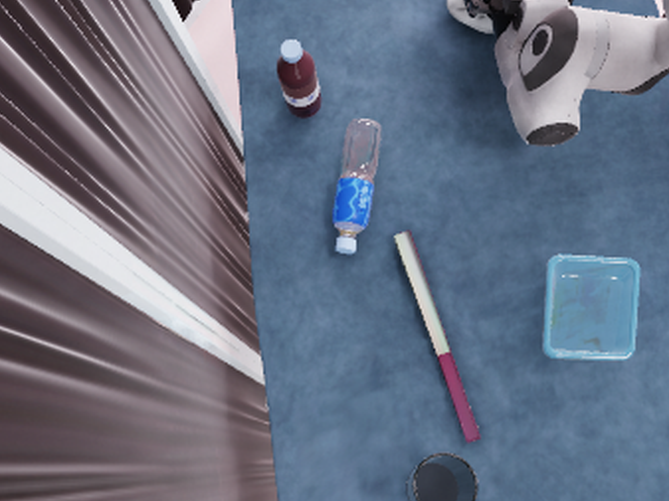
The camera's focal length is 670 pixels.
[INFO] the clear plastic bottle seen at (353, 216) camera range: 101cm
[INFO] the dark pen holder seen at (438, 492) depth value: 95cm
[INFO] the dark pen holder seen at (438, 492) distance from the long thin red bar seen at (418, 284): 30cm
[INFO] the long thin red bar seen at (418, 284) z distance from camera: 101cm
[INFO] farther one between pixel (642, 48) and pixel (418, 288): Pixel (418, 288)
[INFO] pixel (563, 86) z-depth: 88cm
